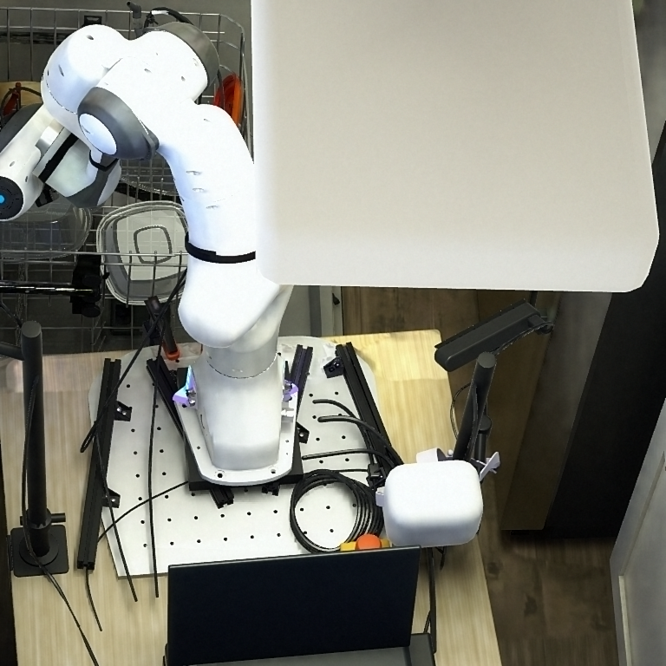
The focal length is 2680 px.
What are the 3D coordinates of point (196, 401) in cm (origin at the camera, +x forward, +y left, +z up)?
(400.6, 20.4, -10.3)

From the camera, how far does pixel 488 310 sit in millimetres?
4992

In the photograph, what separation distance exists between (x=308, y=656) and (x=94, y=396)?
589 mm

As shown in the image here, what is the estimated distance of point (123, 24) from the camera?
4851 millimetres

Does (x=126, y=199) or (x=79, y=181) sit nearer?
(x=79, y=181)

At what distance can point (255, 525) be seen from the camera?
4012 mm

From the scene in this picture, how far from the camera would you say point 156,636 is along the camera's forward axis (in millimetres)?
3912

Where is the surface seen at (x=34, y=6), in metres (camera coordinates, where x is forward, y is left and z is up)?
(4.802, 0.535, 0.584)

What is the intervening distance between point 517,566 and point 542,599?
0.259 ft

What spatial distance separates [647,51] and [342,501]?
839 millimetres

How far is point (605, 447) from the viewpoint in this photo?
4.66 meters

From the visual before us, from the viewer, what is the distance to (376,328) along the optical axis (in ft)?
16.96

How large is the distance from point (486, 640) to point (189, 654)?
47.3 centimetres

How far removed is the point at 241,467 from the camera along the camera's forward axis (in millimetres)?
3992

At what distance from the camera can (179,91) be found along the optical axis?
3.59 meters

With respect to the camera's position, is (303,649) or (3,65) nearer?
(303,649)

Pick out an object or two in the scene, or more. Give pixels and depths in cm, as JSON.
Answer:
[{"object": "dishwasher rack", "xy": [84, 267], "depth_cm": 438.0}]

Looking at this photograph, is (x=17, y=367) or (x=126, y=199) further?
(x=126, y=199)
